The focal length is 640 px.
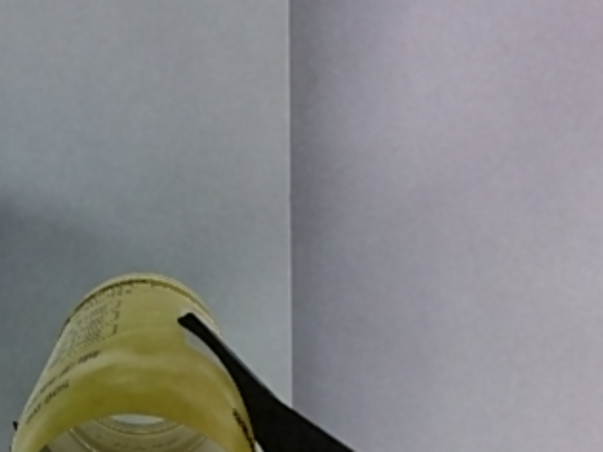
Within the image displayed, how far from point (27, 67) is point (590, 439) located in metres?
0.51

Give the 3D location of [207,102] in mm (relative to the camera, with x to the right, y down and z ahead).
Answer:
(-69, -84, 460)

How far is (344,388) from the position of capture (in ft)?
2.08

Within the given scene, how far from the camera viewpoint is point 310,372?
25.46 inches

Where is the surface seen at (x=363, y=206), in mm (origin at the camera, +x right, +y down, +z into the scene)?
(49, -13, 601)

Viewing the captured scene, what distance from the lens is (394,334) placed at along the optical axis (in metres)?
0.61

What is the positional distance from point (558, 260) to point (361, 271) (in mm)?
152

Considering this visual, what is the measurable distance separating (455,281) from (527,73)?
16.4 centimetres

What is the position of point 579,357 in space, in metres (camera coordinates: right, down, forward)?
(0.210, 0.108, 0.552)

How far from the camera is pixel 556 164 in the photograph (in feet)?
1.77

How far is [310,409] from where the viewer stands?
2.143ft

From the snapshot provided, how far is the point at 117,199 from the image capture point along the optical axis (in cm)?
37.1

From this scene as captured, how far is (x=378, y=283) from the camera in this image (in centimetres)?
60.6

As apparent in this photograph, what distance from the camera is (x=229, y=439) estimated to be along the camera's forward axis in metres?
0.11

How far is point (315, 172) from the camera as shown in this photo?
0.61m
